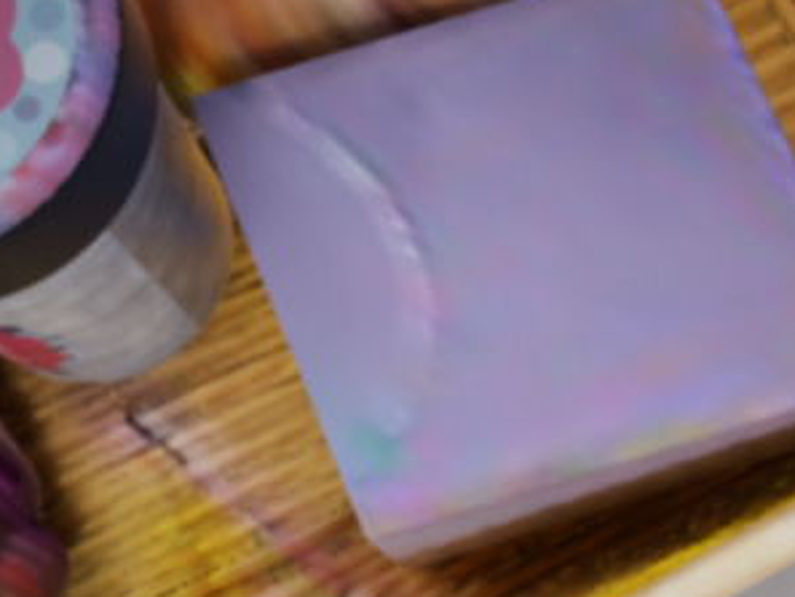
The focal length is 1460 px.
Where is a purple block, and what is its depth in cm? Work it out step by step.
Position in the image: (584, 143)
Edge pixels: (292, 355), (793, 152)
Span in pixels = √((793 - 292)² + (355 - 152)²) = 541 px
Real span ≈ 6.4 cm
Distance from the camera = focal length · real span / span in pixels = 1460 · 6.4 / 541 = 17.3 cm
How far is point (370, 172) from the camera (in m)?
0.17
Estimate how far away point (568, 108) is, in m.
0.17
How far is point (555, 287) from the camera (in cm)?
17.0
